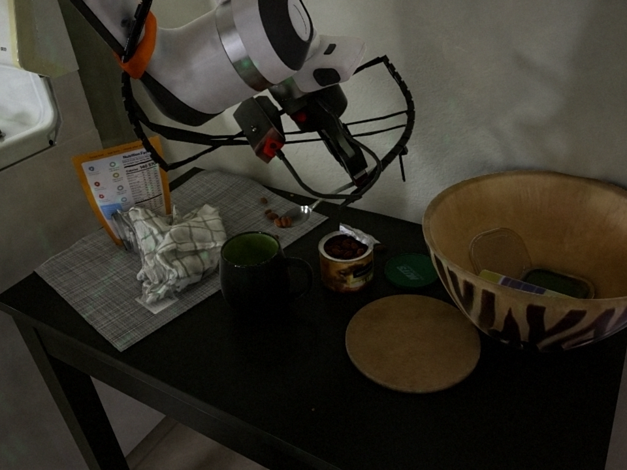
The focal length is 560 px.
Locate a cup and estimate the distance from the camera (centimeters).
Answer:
(253,293), 78.1 centimeters

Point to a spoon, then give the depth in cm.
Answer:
(302, 217), 81.9 cm

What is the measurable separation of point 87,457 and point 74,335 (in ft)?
1.525

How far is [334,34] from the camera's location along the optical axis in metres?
0.918

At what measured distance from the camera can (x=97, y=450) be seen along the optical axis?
113.0 cm

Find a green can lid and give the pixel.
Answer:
(396, 271)

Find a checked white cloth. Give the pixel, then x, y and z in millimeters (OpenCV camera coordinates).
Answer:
(183, 239), at (-215, 8, 928)

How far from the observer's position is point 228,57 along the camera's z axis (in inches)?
21.69

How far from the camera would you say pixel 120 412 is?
143.1 centimetres

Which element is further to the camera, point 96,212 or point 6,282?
point 6,282

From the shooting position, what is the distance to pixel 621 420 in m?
1.007

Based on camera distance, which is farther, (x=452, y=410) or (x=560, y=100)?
(x=560, y=100)

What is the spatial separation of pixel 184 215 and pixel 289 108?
18.18 inches

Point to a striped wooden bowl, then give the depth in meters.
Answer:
[592, 217], 0.819 meters

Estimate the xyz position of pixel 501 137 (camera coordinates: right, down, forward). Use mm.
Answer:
(287, -149, 856)

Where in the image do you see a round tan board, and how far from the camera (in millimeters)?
(439, 352), 747 millimeters

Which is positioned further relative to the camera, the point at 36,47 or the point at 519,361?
the point at 36,47

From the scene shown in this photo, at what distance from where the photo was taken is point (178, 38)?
0.569 m

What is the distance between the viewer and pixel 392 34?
2.836 ft

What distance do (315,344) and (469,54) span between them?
0.475m

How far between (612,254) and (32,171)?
3.285ft

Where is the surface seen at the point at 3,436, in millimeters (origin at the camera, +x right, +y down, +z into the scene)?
(-639, 416, 1151)

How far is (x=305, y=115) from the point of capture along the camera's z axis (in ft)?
2.301
